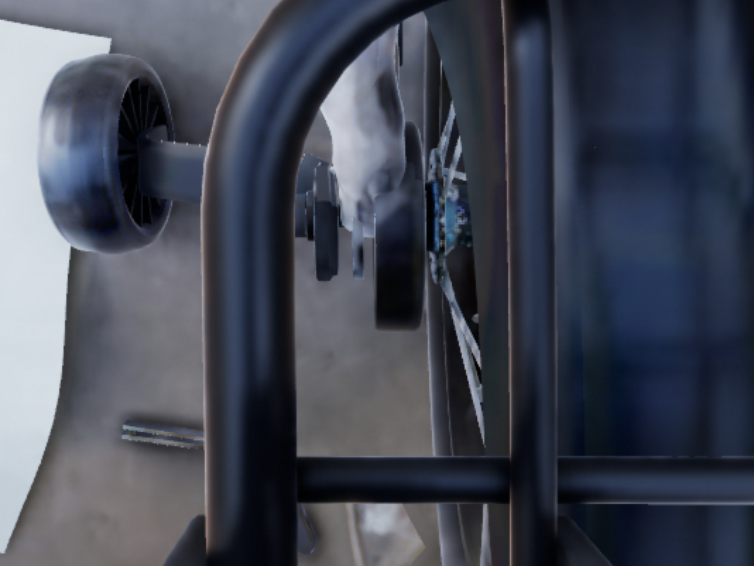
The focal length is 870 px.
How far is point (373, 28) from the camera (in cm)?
8.6
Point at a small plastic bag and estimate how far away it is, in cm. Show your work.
Pixel: (397, 538)
Endpoints: (353, 551), (420, 539)
Apparent size = sqrt((420 - 353)^2 + (551 - 539)^2) = 68 px
Actual size: about 4.1 cm
Distance = focal length * actual size / apparent size = 870 * 4.1 / 68 = 52.5 cm
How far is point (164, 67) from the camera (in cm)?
50.7
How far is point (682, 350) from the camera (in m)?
0.139
